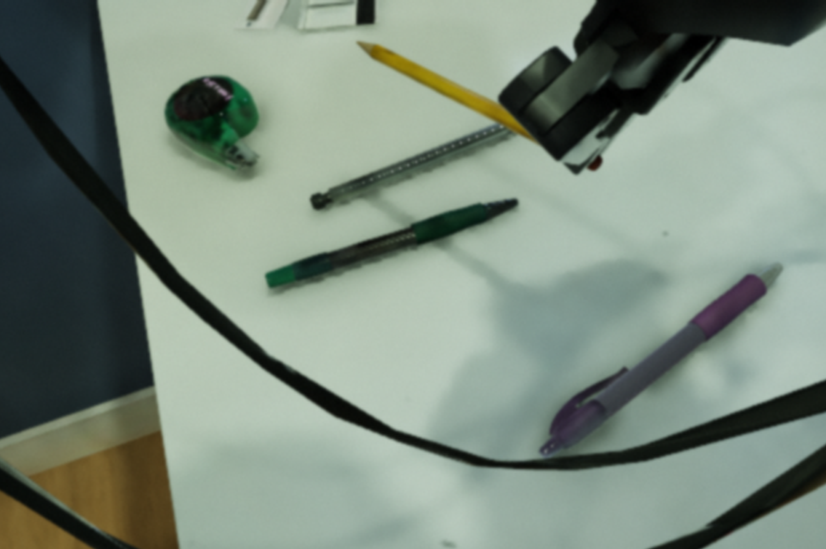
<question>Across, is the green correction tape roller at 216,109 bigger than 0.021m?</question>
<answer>Yes.</answer>
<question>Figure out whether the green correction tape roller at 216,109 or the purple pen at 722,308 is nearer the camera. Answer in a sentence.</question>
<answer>Of the purple pen at 722,308 and the green correction tape roller at 216,109, nearest the camera position is the purple pen.</answer>
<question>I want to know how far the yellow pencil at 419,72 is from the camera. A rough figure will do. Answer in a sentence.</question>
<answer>The distance between the lens and the yellow pencil at 419,72 is 0.44m.</answer>
